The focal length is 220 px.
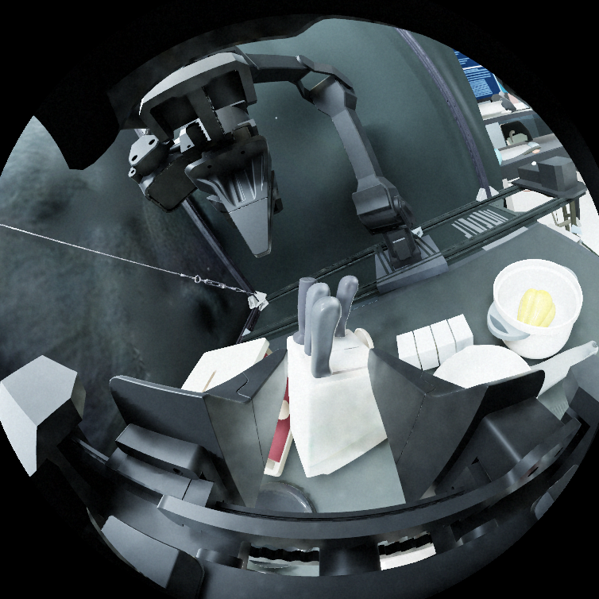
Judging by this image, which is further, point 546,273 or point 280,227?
point 280,227

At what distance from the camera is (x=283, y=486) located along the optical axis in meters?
0.190

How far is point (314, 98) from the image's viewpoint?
30.0cm

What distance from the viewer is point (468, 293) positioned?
274mm

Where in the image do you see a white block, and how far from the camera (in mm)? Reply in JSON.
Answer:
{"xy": [427, 355], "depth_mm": 217}

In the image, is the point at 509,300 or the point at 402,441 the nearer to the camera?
the point at 402,441

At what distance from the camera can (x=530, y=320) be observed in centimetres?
14.5

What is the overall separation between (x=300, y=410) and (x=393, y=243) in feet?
1.071

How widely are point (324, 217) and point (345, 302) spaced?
1.428ft

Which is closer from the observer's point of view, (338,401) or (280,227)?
(338,401)

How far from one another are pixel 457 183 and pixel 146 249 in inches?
30.86

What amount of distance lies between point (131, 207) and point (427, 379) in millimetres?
574

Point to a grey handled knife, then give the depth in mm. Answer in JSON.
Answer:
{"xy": [320, 358], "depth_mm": 137}

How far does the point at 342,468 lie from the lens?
19.1 centimetres

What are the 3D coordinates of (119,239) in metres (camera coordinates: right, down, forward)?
(-0.358, -0.119, 0.333)

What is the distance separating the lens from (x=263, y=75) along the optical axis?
0.648ft

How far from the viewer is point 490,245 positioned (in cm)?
30.9

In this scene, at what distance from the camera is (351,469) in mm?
184

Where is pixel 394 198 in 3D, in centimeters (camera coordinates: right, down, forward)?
(15.8, -16.9, 32.5)
